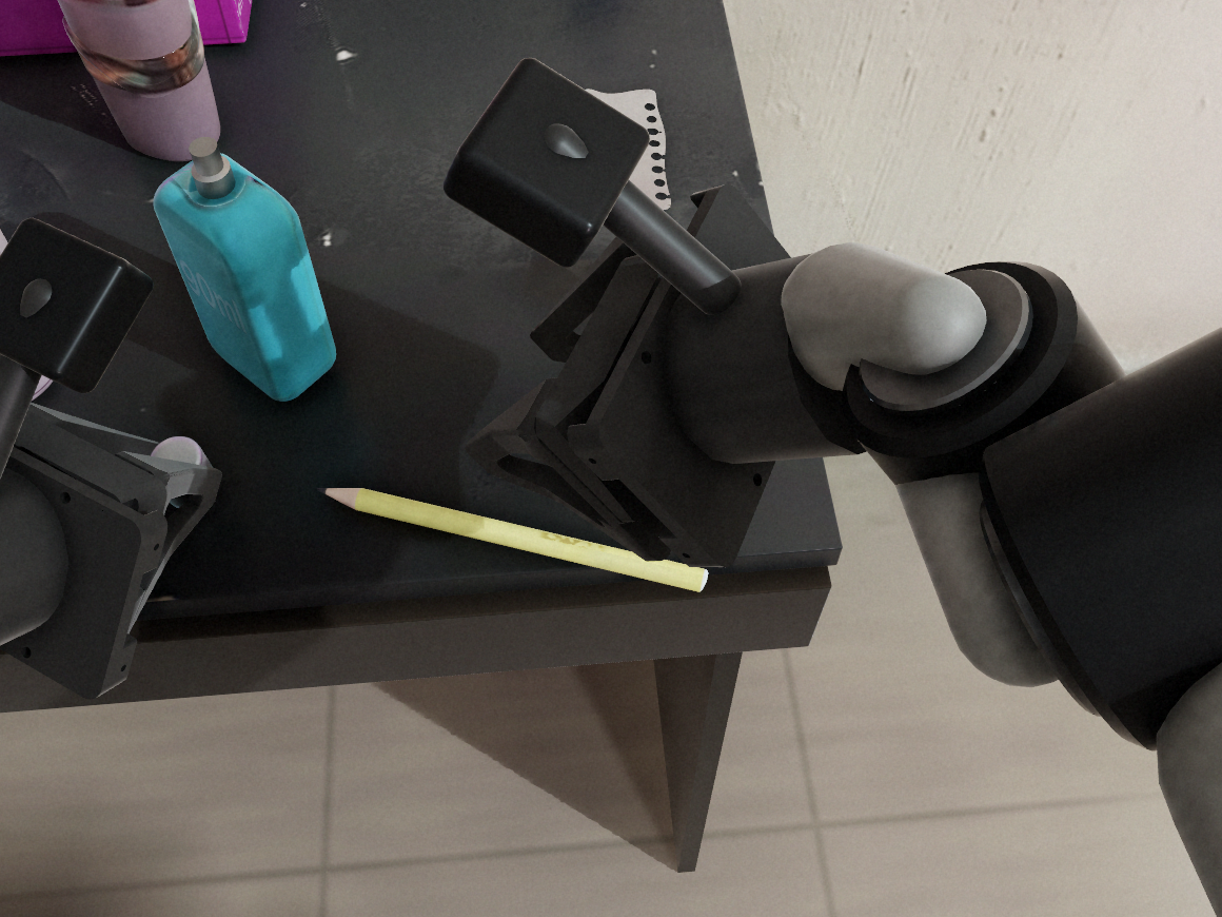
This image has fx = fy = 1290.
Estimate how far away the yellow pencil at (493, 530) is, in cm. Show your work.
Physical size ≈ 16.0 cm
Opposite edges: (317, 488), (706, 581)
Size in the image = sqrt((706 - 317)^2 + (581 - 488)^2) = 400 px
Depth = focal length * physical size / size in the image = 1290 * 16.0 / 400 = 51.6 cm
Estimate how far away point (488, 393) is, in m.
0.558
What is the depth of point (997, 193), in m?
1.189
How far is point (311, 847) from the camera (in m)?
1.208
